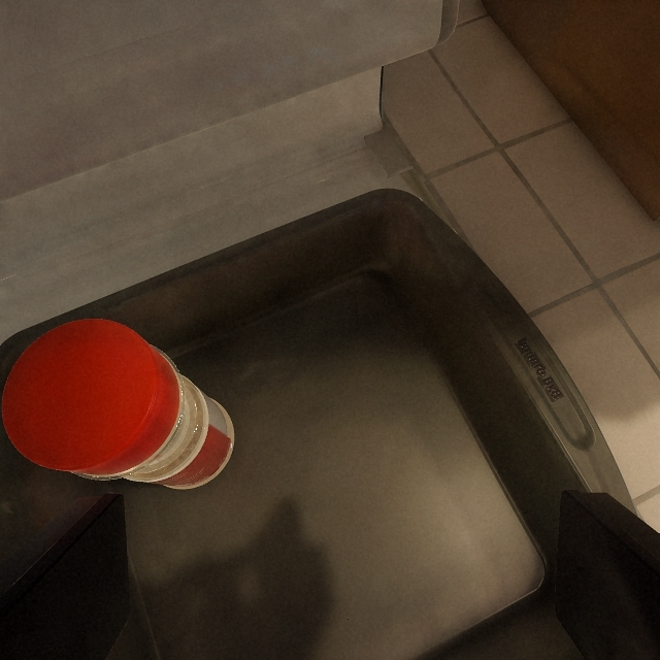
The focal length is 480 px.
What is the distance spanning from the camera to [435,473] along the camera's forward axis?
237 millimetres

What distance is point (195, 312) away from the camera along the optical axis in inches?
9.53

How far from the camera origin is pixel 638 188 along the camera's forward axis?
1.008ft

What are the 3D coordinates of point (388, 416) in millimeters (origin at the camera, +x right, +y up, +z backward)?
(30, -44, -247)

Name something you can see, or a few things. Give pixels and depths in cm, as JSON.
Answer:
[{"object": "red lid spice bottle", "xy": [197, 442], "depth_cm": 18.5}]

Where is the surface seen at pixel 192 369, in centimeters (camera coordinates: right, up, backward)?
(-7.3, -2.1, -25.5)

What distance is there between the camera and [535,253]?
0.299 meters

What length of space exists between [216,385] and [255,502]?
0.063m

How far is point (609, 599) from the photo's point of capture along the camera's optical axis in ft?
0.206

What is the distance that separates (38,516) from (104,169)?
18.1 cm

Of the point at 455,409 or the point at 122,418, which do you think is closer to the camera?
the point at 122,418

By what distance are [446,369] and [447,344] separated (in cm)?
1.5

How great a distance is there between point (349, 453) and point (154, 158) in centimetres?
19.7

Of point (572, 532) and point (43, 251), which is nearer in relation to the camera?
point (572, 532)

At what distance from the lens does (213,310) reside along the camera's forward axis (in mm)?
247

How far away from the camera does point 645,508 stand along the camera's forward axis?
0.251 meters

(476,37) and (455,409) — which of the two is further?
(476,37)

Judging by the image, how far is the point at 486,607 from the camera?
21.7cm
